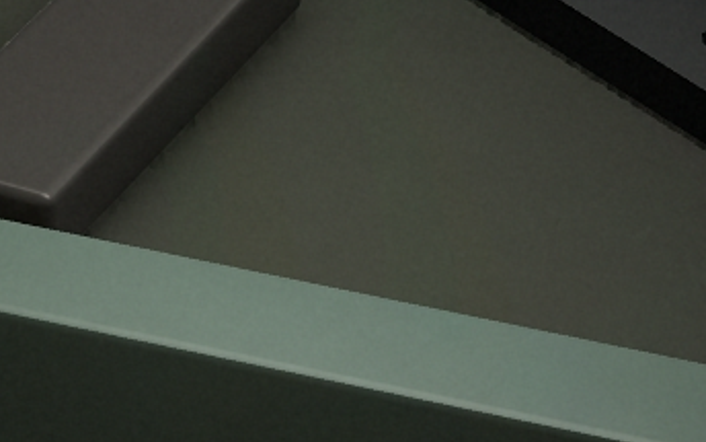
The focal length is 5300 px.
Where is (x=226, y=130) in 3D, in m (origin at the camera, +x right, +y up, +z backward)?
(-0.023, 0.017, -0.978)

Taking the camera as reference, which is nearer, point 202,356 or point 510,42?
point 202,356

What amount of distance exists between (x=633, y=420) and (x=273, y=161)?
0.270 metres

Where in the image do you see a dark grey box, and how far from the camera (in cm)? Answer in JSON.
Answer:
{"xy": [193, 1], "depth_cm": 97.3}

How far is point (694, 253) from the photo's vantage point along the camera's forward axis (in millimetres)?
961

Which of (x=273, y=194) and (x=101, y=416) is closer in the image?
(x=101, y=416)

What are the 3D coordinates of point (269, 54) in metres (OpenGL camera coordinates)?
(-0.016, 0.031, -0.993)

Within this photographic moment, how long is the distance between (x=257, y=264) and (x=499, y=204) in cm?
4.7

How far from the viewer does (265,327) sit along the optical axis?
2.361ft

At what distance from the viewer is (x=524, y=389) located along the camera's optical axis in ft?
2.342

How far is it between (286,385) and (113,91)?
24.6 cm

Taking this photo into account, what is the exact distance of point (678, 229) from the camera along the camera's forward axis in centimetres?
96.5

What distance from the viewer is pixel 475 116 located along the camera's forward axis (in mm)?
984

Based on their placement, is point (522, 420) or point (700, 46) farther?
point (700, 46)

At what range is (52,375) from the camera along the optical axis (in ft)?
2.382

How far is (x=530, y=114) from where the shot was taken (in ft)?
3.232

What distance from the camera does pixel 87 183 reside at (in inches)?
37.23
